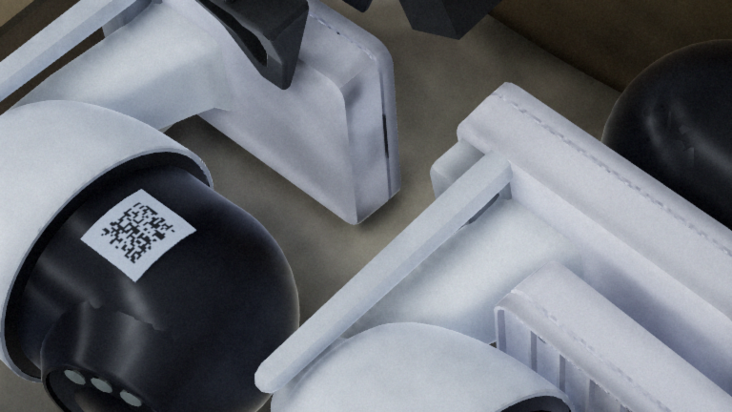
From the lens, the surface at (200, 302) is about 22 inches away.
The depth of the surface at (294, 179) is 27 inches.
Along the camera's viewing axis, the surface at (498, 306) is 22 inches out.
